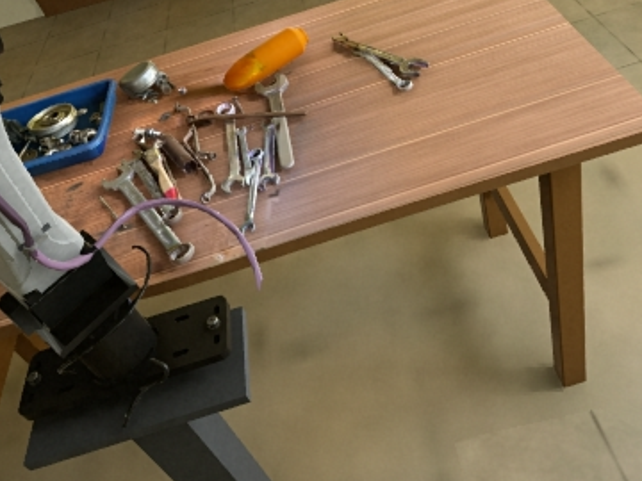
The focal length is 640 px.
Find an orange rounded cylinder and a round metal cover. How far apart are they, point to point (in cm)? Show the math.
Orange rounded cylinder: pixel (264, 54), depth ≈ 97.5 cm
Round metal cover: pixel (56, 125), depth ≈ 98.9 cm
Offset across the image ≈ 34.1 cm
Depth offset = 98.9 - 97.5 = 1.4 cm
Total distance = √(offset across the image² + depth offset²) = √(34.1² + 1.4²) = 34.1 cm
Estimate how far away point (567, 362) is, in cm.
113.3
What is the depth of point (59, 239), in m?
0.494
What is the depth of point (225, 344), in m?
0.587
